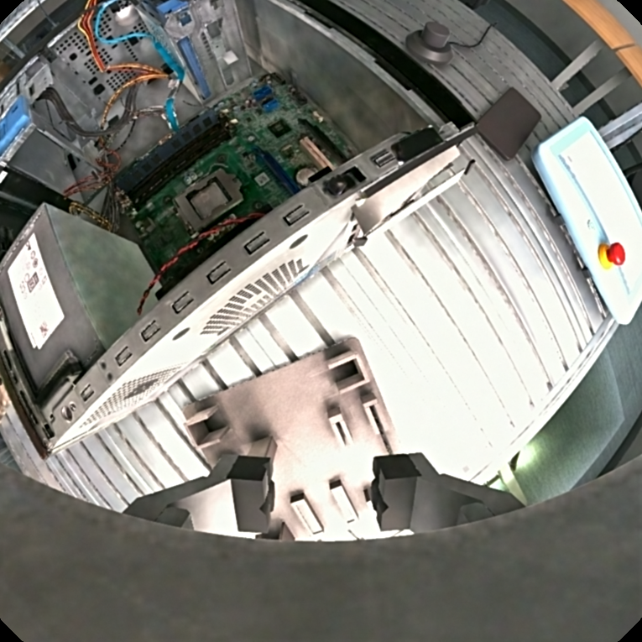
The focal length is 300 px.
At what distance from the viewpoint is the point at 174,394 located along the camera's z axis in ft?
0.994

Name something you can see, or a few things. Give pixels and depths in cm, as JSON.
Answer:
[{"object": "teach pendant", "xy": [594, 212], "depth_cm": 27.1}, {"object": "ram stick", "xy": [174, 144], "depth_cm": 26.4}, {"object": "dark rounded rectangular slab", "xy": [516, 120], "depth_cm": 30.3}, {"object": "dark grey knob", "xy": [436, 43], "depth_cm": 27.6}]

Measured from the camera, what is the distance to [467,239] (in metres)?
0.324

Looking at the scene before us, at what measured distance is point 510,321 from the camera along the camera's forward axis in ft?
1.030

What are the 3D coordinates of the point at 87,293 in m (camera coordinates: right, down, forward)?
(-0.151, -0.018, 0.154)

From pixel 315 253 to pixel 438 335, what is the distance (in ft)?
0.582

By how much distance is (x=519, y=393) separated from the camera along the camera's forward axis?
1.035 feet

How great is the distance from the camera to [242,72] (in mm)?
277

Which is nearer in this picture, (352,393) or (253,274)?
(253,274)

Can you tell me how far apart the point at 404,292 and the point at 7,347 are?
36.3 centimetres

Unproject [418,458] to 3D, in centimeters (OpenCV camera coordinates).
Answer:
(2.7, 3.9, 7.5)

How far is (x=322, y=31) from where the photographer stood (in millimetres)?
140

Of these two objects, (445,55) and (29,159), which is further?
(445,55)

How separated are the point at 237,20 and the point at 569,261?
509mm

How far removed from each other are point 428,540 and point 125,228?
38.2 cm

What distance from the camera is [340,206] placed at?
14.3 cm

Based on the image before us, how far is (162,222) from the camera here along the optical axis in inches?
11.17

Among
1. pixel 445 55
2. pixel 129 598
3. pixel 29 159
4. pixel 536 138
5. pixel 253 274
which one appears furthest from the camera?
pixel 536 138
